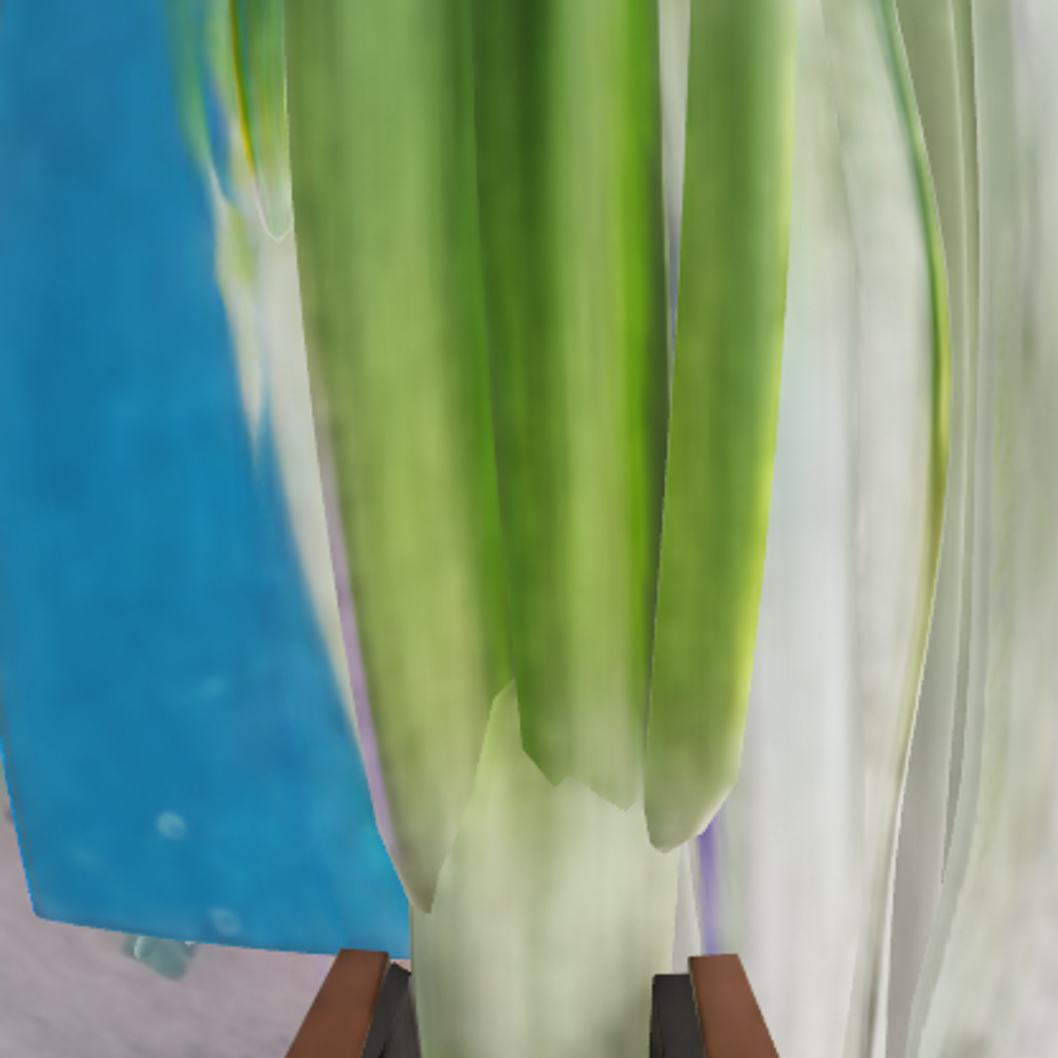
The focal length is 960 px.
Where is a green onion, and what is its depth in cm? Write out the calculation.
Position in the image: (490, 506)
Edge pixels: (312, 400), (778, 400)
Size in pixels = 778 - 312 = 466 px
Actual size ≈ 3.1 cm
Depth = focal length · actual size / size in pixels = 960 · 3.1 / 466 = 6.4 cm
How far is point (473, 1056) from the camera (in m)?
0.067
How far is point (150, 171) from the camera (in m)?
0.214
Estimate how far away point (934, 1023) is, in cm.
11.3
